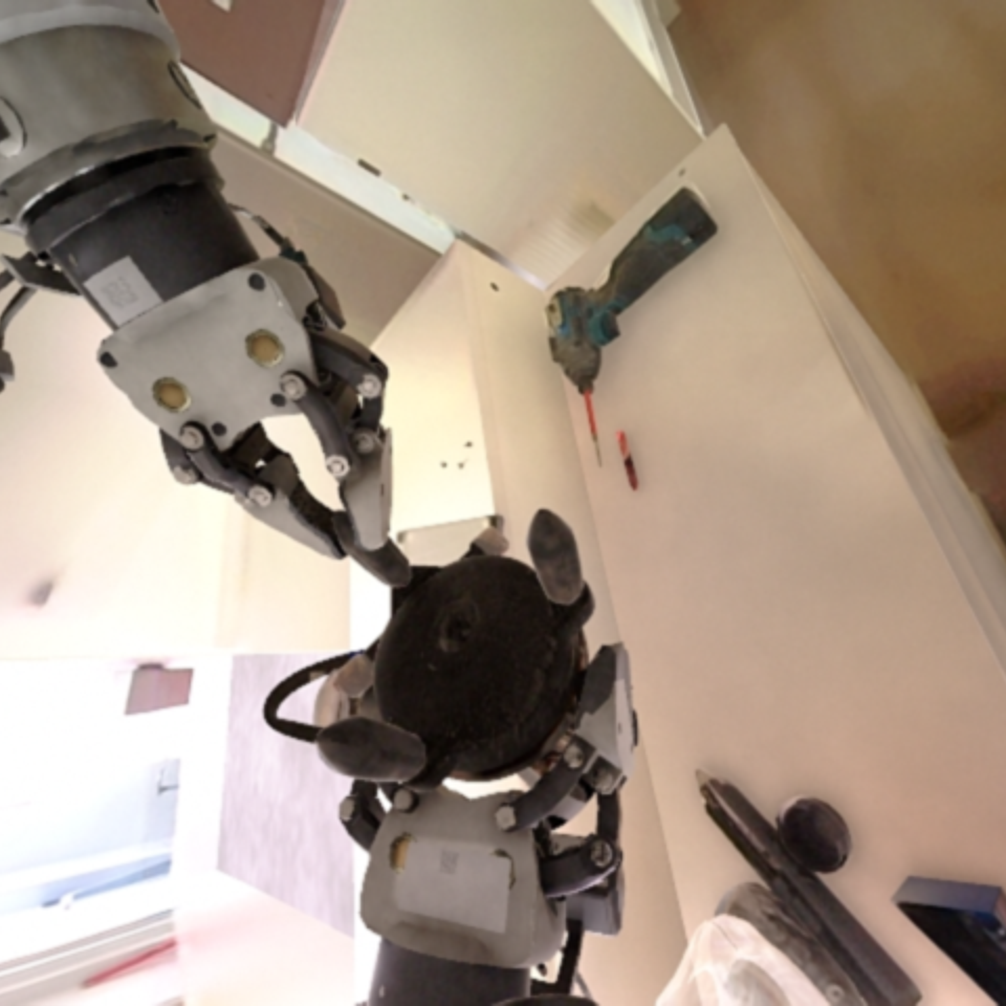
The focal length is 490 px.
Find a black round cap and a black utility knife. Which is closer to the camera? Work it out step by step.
Black round cap: at (814, 818), depth ~ 34.6 cm
Black utility knife: at (893, 983), depth ~ 30.2 cm
Depths: 30.2 < 34.6
Answer: black utility knife
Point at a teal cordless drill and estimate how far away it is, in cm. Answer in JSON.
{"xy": [652, 250], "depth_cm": 49.6}
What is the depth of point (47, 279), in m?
0.168
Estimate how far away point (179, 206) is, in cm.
15.0
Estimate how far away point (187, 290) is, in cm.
15.5
